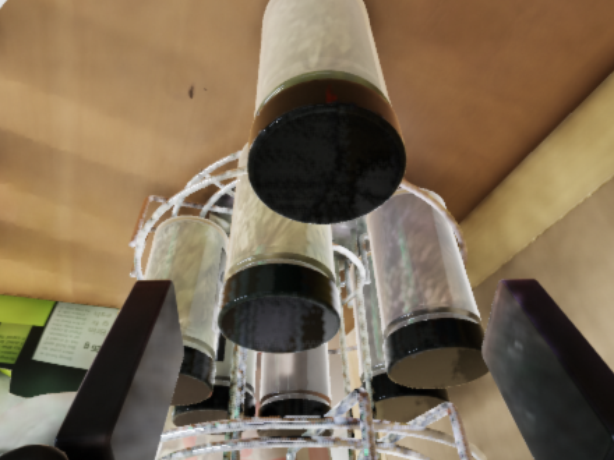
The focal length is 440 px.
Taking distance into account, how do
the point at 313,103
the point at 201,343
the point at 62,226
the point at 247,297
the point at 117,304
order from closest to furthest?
the point at 313,103, the point at 247,297, the point at 201,343, the point at 62,226, the point at 117,304

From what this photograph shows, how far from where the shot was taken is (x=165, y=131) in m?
0.221

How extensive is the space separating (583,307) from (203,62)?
0.196 meters

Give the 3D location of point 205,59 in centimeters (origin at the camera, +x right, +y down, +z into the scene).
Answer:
(-4.5, -7.5, 19.2)

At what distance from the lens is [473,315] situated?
18.9cm

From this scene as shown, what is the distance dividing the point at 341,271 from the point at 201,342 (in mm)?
136

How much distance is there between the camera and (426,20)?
7.19 inches

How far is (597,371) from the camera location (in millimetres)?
70

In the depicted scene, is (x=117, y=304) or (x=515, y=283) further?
(x=117, y=304)

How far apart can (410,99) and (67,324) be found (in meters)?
0.286

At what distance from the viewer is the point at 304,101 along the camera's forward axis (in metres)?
0.110

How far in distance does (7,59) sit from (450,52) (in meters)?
0.193

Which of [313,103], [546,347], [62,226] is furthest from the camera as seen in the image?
[62,226]

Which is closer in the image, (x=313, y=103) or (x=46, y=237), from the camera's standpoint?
(x=313, y=103)

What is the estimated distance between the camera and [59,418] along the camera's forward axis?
0.062 meters

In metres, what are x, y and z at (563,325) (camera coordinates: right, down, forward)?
(0.044, 0.016, 0.079)

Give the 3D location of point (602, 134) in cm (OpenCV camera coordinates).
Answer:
(12.9, -4.2, 19.9)

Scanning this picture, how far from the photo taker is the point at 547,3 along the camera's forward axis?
0.179 metres

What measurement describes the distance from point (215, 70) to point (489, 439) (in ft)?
0.730

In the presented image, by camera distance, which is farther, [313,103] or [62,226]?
[62,226]

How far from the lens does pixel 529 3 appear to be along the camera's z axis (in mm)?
179

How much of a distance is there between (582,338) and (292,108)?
0.077 m

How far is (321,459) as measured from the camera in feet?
1.297
